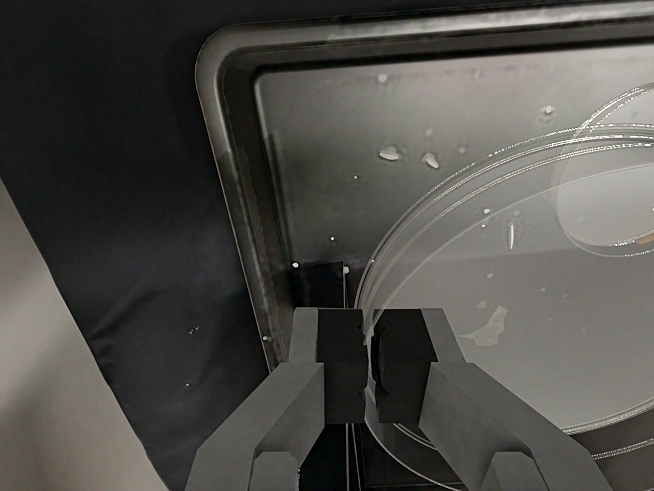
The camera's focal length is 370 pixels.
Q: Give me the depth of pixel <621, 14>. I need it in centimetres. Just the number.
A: 13.9
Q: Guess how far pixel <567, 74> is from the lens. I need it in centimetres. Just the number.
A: 18.0
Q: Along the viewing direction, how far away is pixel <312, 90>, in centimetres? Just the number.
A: 18.3
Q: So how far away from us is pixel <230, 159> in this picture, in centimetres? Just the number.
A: 16.5
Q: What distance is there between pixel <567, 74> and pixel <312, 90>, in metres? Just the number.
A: 0.123
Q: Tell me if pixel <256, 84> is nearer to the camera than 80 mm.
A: Nope.
